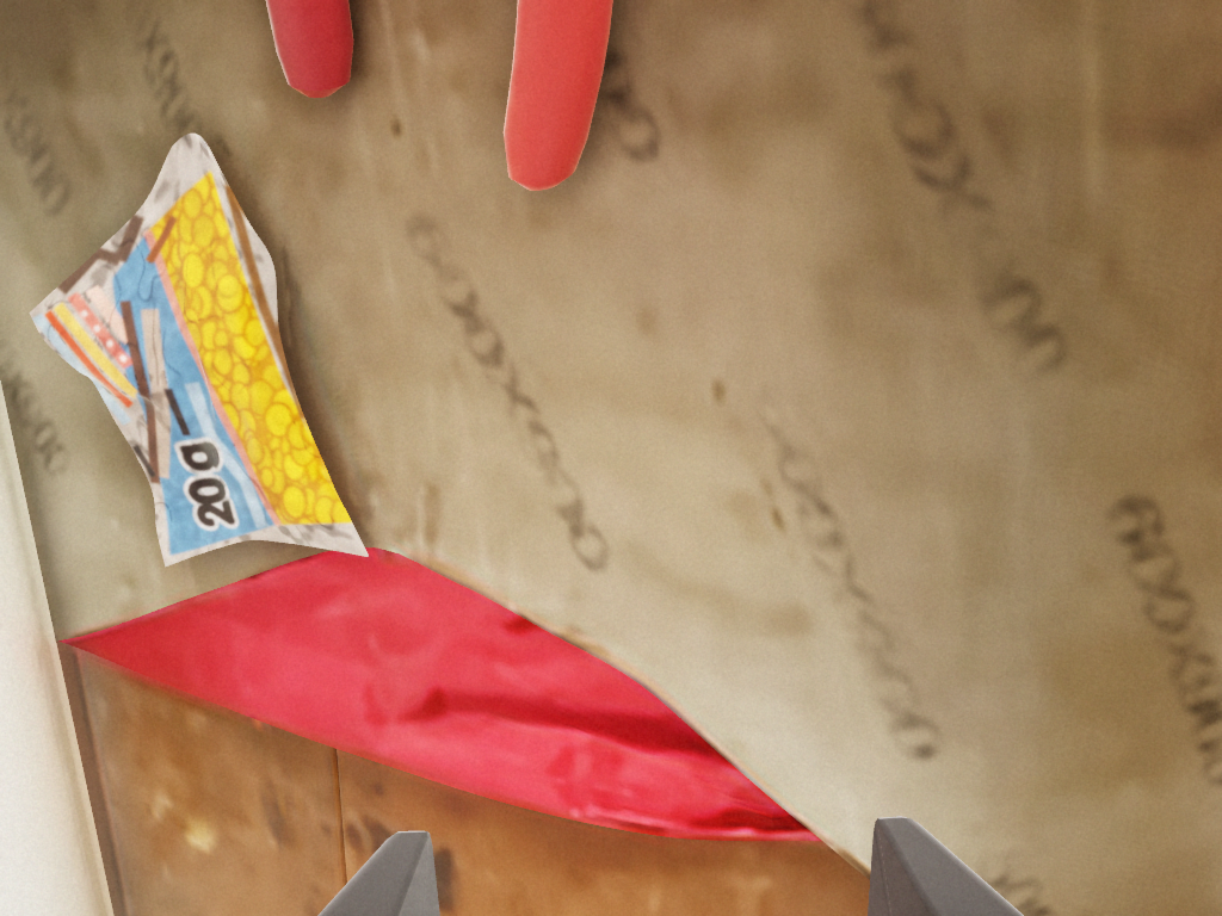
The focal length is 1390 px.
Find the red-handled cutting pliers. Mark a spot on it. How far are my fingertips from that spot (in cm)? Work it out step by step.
Where the fingertips would meet: pixel (653, 882), depth ≈ 11.5 cm
Red-handled cutting pliers: pixel (561, 70), depth ≈ 20.9 cm
Forward = object depth − fingertip depth = 20.9 − 11.5 = 9.4 cm
Right of the fingertips ≈ -1.1 cm
Down from the fingertips ≈ -9.4 cm
Distance = √(forward² + right² + down²) = √(9.4² + (-1.1)² + (-9.4)²) = 13.3 cm
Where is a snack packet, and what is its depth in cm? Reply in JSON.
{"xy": [180, 299], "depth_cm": 28.9}
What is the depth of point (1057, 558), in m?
0.230
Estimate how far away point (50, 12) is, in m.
0.298
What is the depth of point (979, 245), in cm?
20.6
